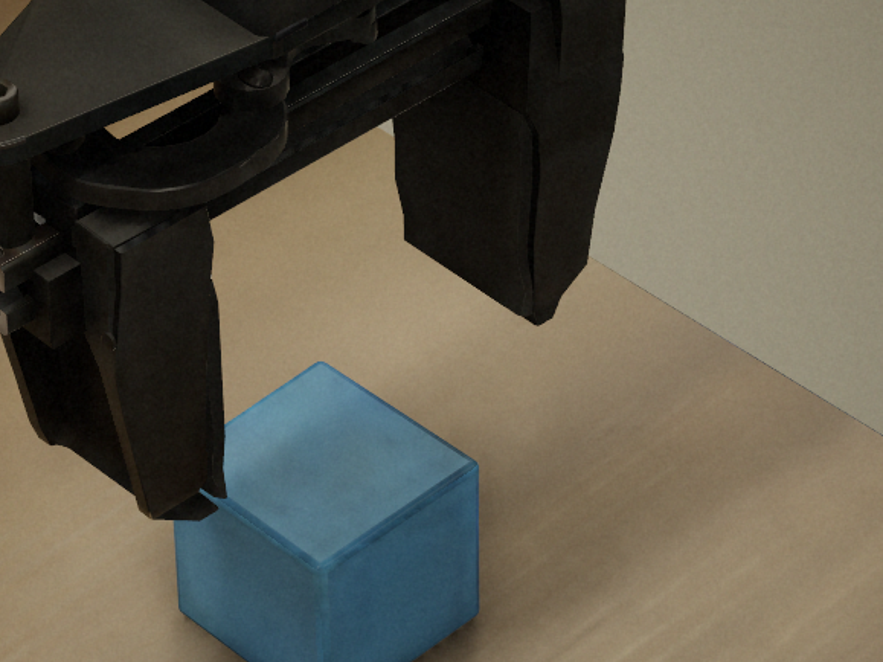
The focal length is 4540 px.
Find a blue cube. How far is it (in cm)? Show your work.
Pixel: (328, 546)
Edge pixels: (245, 660), (421, 425)
Apparent size = √((421 - 245)² + (660 - 425)²) = 294 px
Physical size ≈ 4.0 cm
Distance from the camera = focal length · physical size / apparent size = 4540 · 4.0 / 294 = 61.8 cm
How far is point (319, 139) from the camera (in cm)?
55.1
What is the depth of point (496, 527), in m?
0.635
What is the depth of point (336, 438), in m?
0.607
